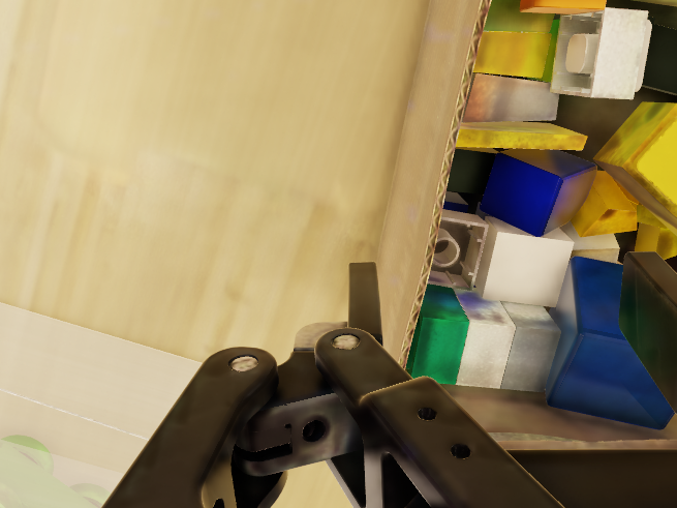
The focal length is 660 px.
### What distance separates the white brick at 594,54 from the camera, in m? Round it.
0.25 m

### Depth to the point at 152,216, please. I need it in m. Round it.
0.33 m

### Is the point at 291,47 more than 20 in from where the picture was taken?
no

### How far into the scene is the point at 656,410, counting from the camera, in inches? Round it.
11 in

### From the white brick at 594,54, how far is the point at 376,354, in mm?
187 mm

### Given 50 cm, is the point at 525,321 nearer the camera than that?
yes

